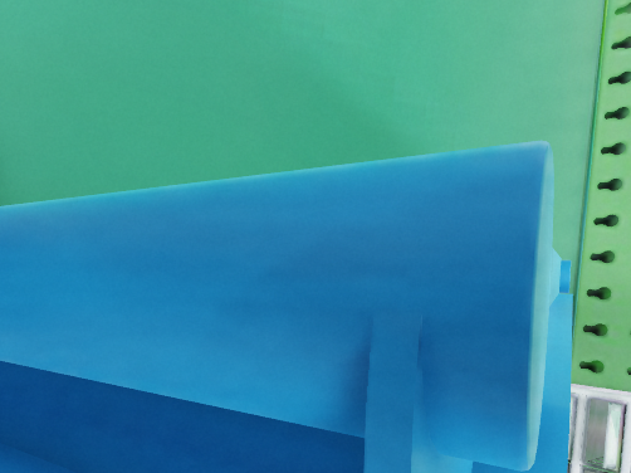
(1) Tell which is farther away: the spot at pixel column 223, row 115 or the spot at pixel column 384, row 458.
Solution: The spot at pixel column 223, row 115
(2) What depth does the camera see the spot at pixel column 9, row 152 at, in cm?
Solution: Roughly 17 centimeters
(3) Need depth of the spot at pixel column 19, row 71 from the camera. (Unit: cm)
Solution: Roughly 18 centimeters
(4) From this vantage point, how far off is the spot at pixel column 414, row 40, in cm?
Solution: Roughly 43 centimeters
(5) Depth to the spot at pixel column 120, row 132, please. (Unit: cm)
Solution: Roughly 21 centimeters
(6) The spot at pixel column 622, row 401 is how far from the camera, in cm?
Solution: Roughly 61 centimeters
